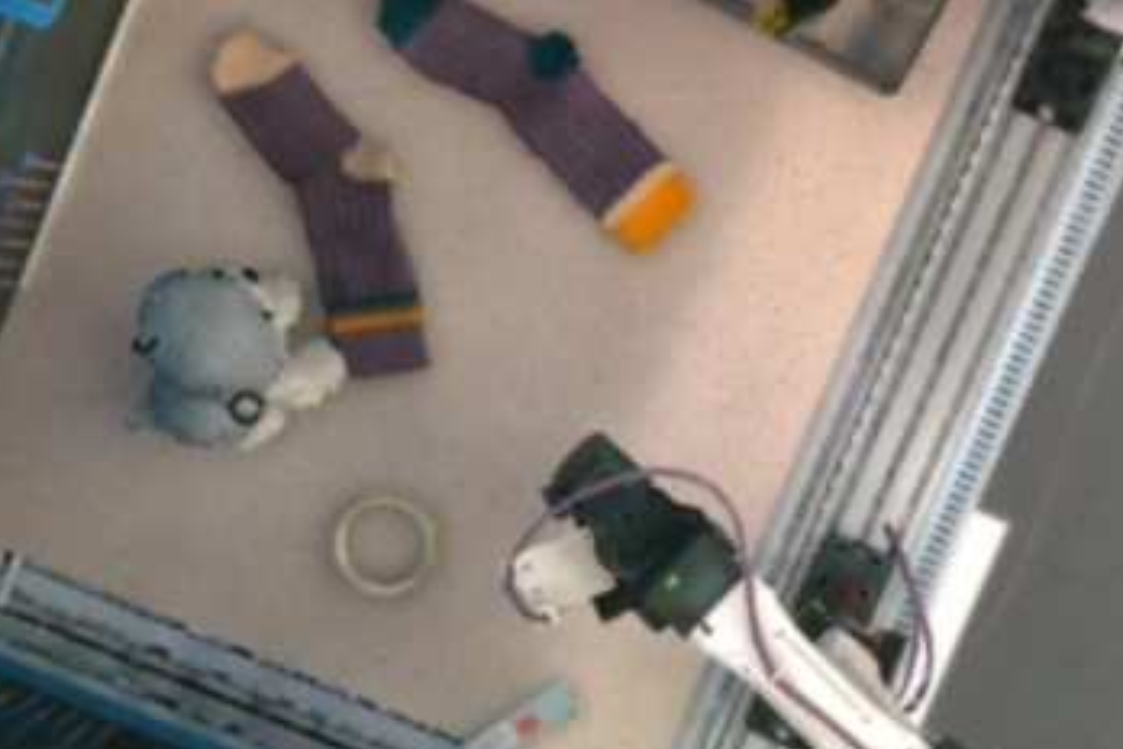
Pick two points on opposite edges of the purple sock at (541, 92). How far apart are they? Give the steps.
Physical size ≈ 8.9 cm
Endpoints: (511, 128), (577, 52)
Size in pixels = sqrt((577 - 511)^2 + (128 - 52)^2) = 101 px
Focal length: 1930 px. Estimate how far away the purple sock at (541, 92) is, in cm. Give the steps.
Depth = focal length * physical size / size in pixels = 1930 * 8.9 / 101 = 170.1 cm
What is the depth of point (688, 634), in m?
1.376
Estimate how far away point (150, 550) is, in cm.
175.3
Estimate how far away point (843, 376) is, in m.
1.764
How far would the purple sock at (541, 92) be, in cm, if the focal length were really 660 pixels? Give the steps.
Depth = focal length * physical size / size in pixels = 660 * 8.9 / 101 = 58.2 cm
